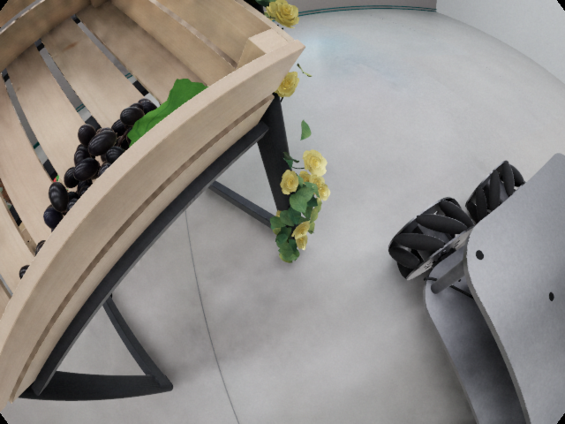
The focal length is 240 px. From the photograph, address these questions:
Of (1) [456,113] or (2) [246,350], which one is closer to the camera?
(2) [246,350]

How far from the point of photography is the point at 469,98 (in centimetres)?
81.6

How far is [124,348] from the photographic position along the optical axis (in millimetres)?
476

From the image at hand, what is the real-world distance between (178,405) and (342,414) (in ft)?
1.198

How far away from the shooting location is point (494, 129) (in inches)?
27.05

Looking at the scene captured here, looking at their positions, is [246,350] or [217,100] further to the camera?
[246,350]

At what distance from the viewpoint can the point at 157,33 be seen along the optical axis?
0.225m

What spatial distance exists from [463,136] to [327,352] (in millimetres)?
860

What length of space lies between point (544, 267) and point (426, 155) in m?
0.567

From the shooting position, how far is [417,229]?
414 millimetres

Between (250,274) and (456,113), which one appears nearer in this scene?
(250,274)

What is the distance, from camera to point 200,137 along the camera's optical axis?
153 millimetres

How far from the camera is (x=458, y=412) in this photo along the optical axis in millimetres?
279

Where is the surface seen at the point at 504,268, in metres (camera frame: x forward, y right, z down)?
(0.189, 0.262, 0.066)

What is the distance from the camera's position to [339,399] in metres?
0.367

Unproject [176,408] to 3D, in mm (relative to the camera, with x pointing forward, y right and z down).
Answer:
(384, -248, 458)

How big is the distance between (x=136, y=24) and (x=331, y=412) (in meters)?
0.760

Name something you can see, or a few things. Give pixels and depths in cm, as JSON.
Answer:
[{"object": "yellow rose garland", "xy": [317, 160], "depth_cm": 29.9}]
